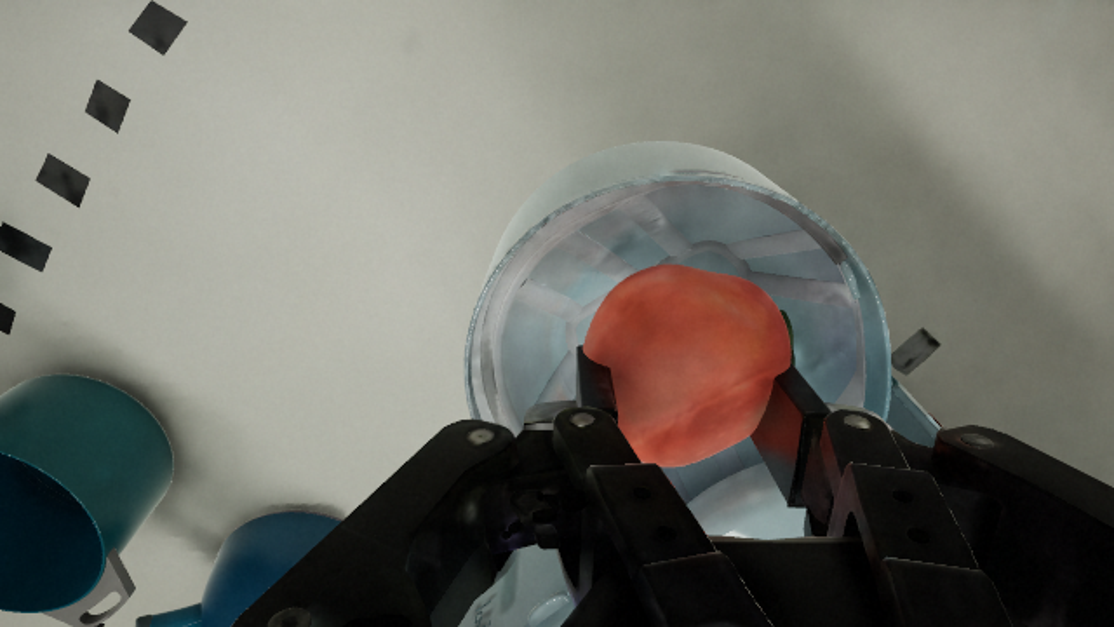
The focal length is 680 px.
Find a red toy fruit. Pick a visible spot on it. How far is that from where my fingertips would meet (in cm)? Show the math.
Where the fingertips would meet: at (674, 381), depth ~ 17.2 cm
Red toy fruit: at (688, 354), depth ~ 14.3 cm
Forward = object depth - fingertip depth = 14.3 - 17.2 = -2.9 cm
Right of the fingertips ~ -0.2 cm
Down from the fingertips ~ -0.9 cm
Straight-line distance = sqrt(forward**2 + right**2 + down**2) = sqrt((-2.9)**2 + (-0.2)**2 + (-0.9)**2) = 3.0 cm
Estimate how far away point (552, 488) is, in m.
0.12
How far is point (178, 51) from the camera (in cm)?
33.3
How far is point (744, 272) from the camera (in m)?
0.21
